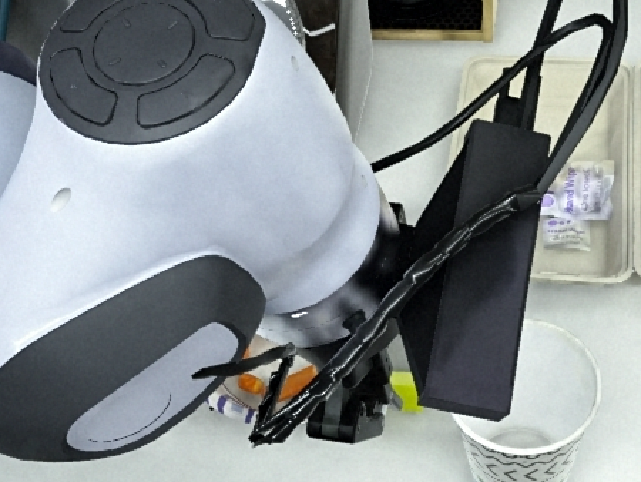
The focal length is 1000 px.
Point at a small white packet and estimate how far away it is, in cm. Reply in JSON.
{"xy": [569, 236], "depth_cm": 75.7}
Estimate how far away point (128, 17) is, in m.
0.309
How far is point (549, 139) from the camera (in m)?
0.465
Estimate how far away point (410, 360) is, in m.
0.443
